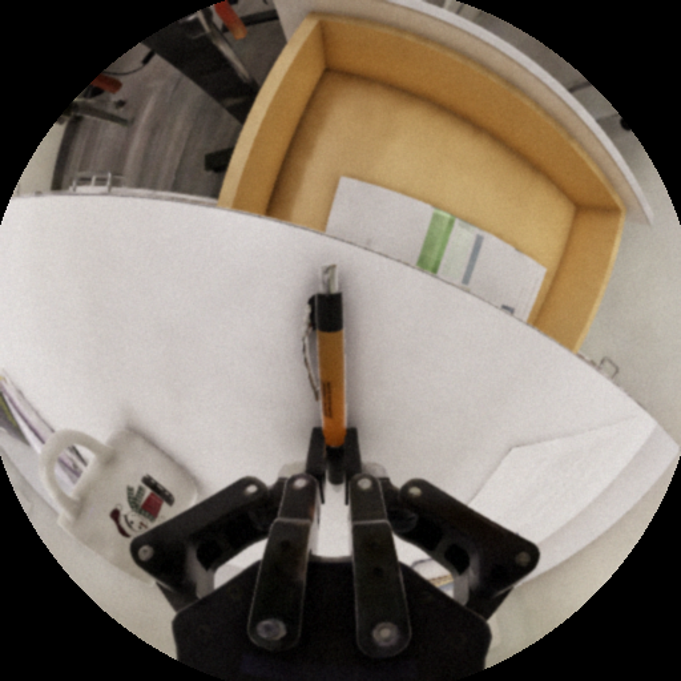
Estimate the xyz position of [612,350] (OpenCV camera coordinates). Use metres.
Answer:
(0.771, 0.028, 0.394)

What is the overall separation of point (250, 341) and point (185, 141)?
119.0 cm

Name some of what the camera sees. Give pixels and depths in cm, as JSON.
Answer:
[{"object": "white mug", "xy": [111, 496], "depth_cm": 8.9}]

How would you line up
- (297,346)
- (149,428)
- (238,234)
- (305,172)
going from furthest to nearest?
(305,172) → (149,428) → (297,346) → (238,234)

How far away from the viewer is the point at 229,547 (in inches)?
2.47

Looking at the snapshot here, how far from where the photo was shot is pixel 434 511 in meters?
0.065

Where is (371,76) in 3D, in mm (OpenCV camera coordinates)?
(32, -272, 149)

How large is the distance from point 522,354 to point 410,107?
257 mm

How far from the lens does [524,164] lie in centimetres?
18.2

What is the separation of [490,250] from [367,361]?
0.213 m

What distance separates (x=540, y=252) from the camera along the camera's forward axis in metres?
0.227

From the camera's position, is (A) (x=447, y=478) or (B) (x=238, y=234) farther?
(A) (x=447, y=478)

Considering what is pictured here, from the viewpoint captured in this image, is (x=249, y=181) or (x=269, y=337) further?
(x=249, y=181)

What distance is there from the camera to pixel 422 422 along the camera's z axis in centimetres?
12.7

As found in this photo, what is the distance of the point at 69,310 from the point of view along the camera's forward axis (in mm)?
98

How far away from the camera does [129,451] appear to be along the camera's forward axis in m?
0.124

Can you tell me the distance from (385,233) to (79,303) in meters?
0.261

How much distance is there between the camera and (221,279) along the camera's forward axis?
0.095 meters
